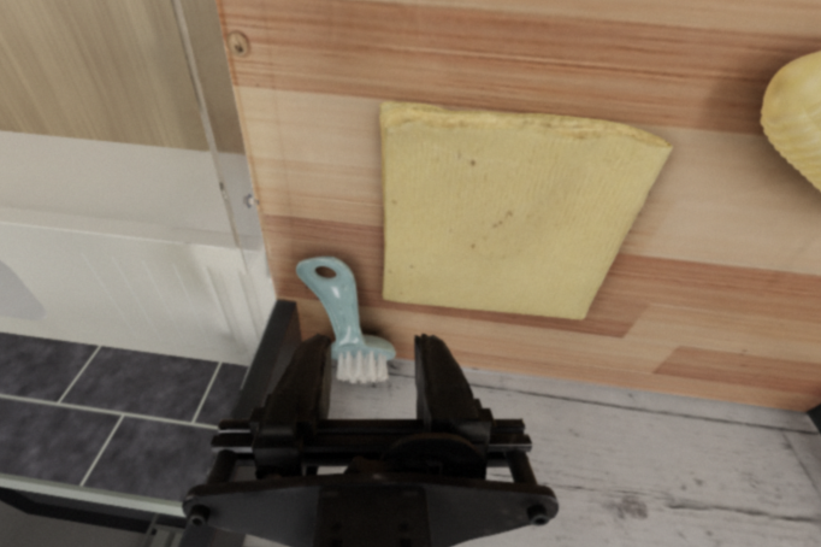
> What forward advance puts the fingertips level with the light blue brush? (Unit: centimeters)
6
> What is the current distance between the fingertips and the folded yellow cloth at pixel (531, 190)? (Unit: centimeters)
9
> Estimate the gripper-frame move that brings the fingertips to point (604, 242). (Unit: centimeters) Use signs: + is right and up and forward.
[+10, +4, +3]
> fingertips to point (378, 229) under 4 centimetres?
No
